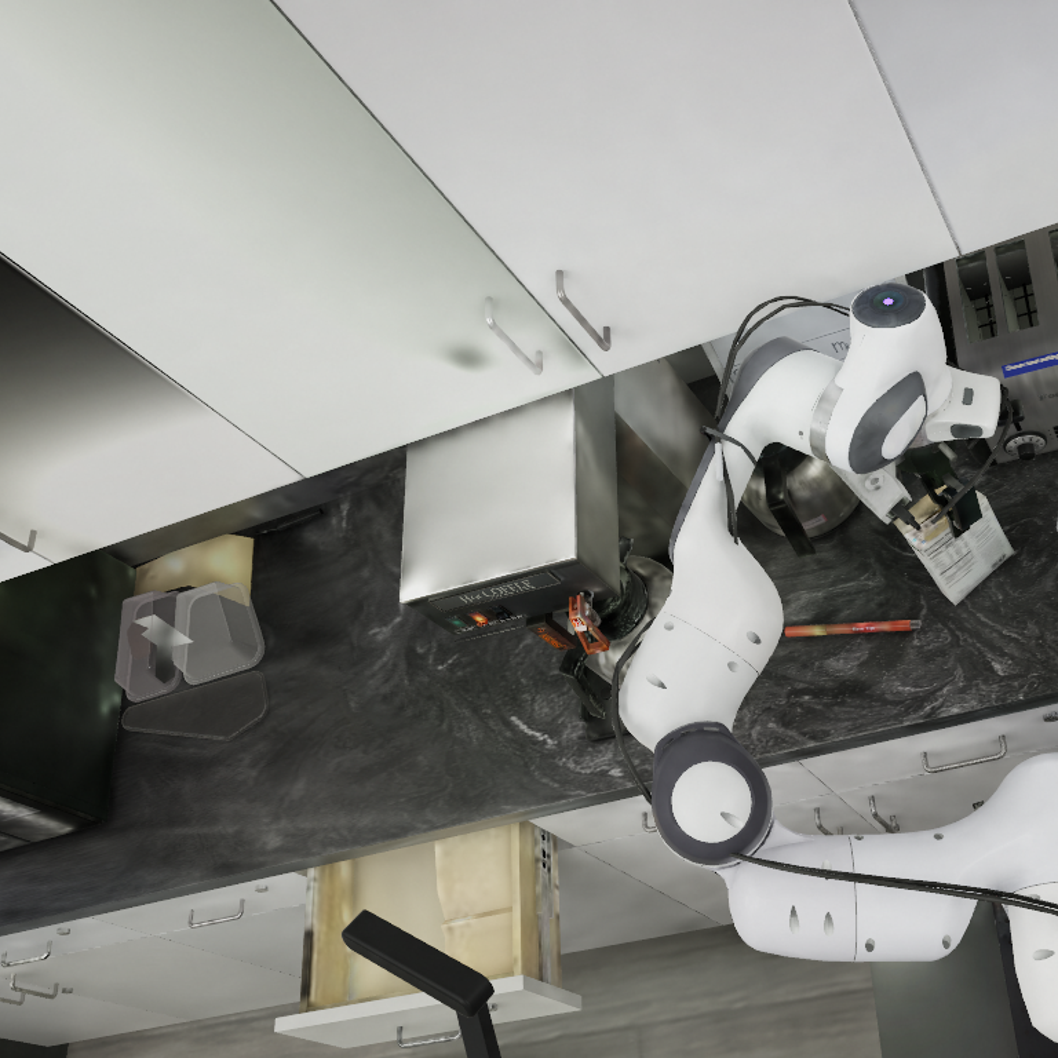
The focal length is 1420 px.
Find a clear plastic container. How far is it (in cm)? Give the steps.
Pixel: (194, 623)
Edge pixels: (117, 654), (256, 613)
Apparent span = sqrt((256 - 117)^2 + (654 - 613)^2) = 145 px
Actual span: about 24.4 cm
Depth = focal length * actual span / apparent span = 1420 * 24.4 / 145 = 239.0 cm
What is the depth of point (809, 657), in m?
1.797
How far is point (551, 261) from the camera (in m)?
1.373
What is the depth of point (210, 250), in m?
1.332
